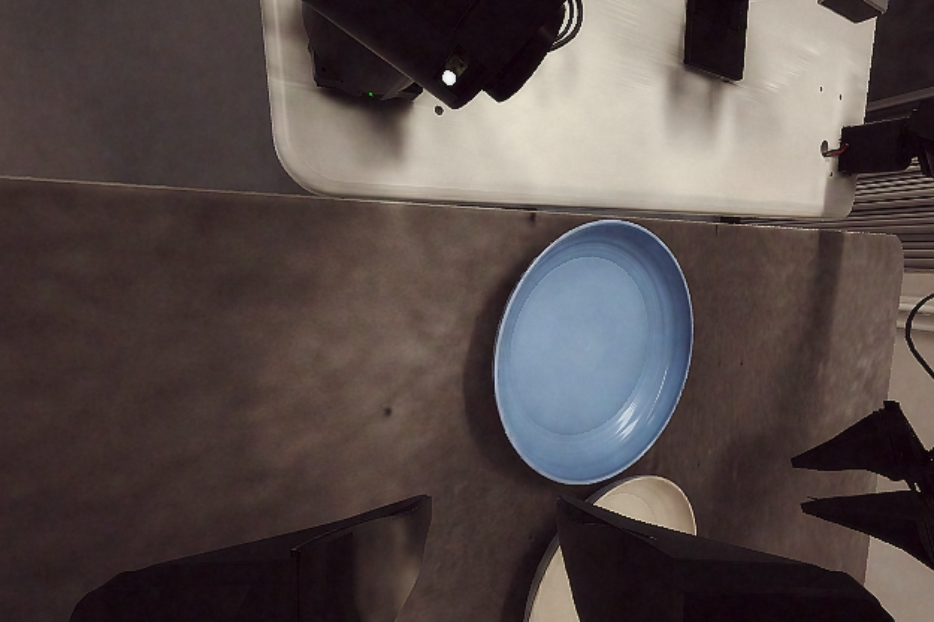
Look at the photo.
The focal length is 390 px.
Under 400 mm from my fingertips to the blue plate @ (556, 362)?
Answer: Yes.
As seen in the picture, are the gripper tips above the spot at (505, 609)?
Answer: Yes.
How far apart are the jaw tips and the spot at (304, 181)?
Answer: Straight-line range from the fingertips to the spot at (304, 181): 179 mm.
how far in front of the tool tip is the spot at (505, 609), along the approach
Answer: The spot at (505, 609) lies ahead of the gripper tips, along the gripper axis, by 172 mm.
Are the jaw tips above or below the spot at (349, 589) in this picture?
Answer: In the picture, the jaw tips are above the spot at (349, 589).
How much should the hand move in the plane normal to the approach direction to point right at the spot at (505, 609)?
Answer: In the end effector's frame, pointing the fingers straight at the spot at (505, 609) calls for a shift of 9 mm to the right and 176 mm down.
